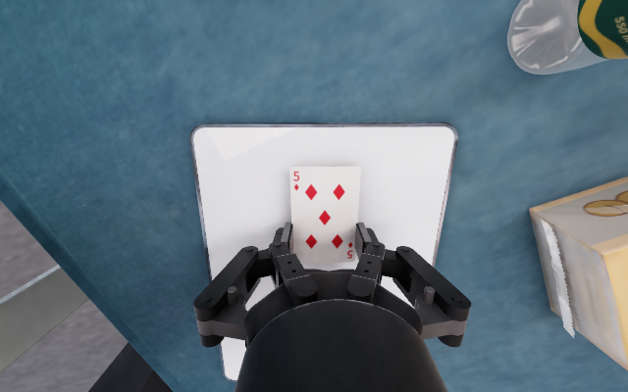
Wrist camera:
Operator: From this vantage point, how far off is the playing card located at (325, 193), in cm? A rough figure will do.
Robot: 20 cm
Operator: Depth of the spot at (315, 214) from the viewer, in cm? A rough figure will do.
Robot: 21 cm
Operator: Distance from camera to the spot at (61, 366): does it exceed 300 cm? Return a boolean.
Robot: false
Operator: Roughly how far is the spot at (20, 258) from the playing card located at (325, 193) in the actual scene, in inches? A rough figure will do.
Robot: 62 in
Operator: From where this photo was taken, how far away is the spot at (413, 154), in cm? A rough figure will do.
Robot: 21 cm
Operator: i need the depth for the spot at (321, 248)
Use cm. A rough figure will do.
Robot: 22 cm
